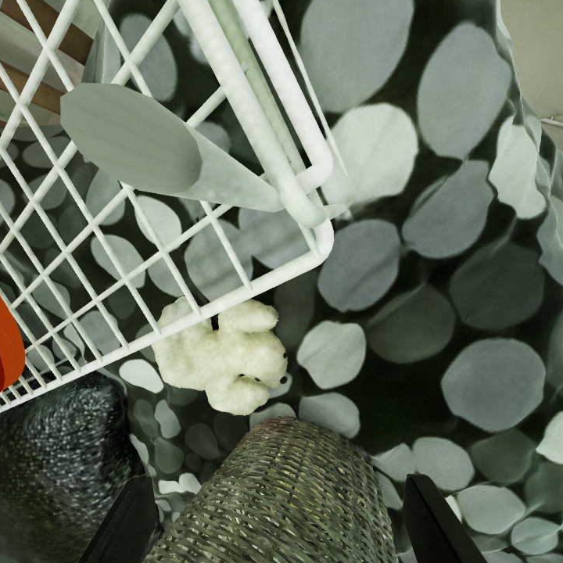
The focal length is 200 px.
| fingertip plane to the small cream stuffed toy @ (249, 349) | 13.4 centimeters |
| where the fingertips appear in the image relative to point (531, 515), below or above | above |
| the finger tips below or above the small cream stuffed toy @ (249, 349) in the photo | below |
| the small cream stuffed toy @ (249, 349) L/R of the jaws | left |
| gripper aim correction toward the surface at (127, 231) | left 20.1 centimeters, up 9.8 centimeters |
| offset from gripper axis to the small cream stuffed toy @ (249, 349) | left 2.8 centimeters, down 2.9 centimeters |
